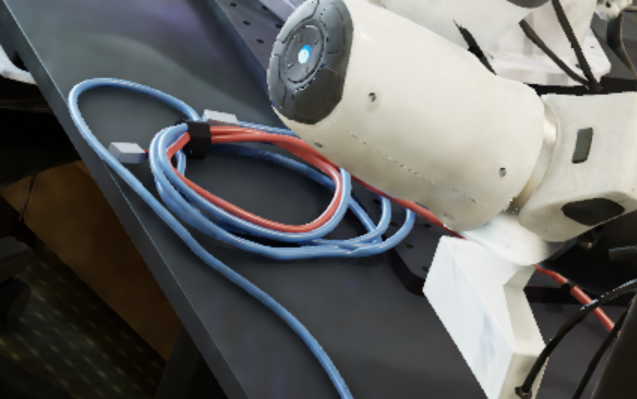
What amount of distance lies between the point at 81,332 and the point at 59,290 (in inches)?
2.96

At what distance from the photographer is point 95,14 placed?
201.4cm

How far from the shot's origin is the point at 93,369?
292.7 centimetres

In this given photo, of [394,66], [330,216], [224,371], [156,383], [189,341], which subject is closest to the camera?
[394,66]

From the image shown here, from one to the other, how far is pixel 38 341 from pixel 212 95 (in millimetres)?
1019

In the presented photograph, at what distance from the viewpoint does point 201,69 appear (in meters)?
1.993

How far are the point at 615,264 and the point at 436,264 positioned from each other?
0.391 ft

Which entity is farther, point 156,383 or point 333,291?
point 156,383

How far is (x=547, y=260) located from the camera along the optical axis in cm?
160.9

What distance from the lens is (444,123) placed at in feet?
5.020

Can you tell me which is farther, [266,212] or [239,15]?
[239,15]

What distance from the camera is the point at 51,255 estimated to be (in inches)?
121.77

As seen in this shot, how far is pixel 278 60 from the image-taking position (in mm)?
1551

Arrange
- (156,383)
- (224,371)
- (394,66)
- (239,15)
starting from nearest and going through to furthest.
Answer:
(394,66)
(224,371)
(239,15)
(156,383)

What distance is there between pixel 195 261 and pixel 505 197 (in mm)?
271

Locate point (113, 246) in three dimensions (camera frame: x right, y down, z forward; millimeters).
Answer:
(-203, 47, 2907)

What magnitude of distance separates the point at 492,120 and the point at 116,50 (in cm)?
48.8

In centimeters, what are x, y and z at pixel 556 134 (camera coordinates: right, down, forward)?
(12.7, -3.5, 157.0)

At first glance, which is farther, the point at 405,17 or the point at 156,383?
the point at 156,383

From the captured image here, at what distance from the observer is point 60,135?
2397mm

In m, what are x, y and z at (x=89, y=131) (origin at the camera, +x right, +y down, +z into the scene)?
(-0.144, -0.043, 1.851)

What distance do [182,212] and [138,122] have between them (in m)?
0.129

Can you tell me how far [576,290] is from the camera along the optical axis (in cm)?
184.7
